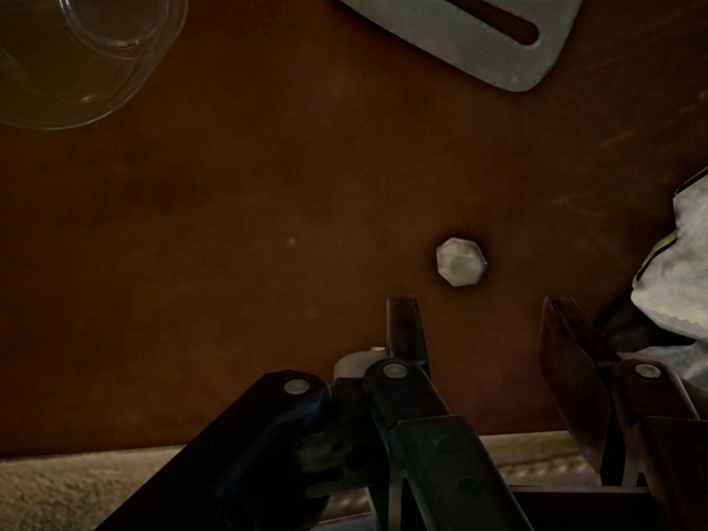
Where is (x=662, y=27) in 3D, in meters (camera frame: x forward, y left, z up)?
(0.190, -0.087, 0.067)

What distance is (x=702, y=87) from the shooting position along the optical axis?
0.643 feet

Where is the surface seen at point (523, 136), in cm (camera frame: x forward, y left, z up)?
(20.0, -5.1, 3.8)

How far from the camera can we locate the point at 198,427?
23.4 cm

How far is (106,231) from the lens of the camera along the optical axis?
0.684 feet

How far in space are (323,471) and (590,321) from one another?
0.233 feet

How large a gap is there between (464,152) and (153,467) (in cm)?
15.3

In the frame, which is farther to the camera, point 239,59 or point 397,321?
point 239,59

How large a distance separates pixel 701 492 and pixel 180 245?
16.2 centimetres

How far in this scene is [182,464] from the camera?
0.099 meters

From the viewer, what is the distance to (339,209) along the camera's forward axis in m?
0.207

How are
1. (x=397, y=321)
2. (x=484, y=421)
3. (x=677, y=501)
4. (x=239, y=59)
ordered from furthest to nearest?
1. (x=484, y=421)
2. (x=239, y=59)
3. (x=397, y=321)
4. (x=677, y=501)

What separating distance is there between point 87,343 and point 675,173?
19.5 centimetres

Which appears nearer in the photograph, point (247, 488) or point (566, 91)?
point (247, 488)

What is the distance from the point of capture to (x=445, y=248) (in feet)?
0.671

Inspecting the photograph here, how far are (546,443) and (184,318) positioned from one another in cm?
13.3

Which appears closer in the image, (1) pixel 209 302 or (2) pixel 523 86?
(2) pixel 523 86

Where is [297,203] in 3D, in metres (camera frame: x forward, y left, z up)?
(0.206, 0.018, 0.019)

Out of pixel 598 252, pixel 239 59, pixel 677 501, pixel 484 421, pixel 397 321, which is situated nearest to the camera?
pixel 677 501

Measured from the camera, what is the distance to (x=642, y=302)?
190 mm

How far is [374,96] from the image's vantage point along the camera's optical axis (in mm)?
195

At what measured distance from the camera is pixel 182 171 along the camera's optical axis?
20.2 cm

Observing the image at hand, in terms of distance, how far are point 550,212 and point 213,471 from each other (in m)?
0.145
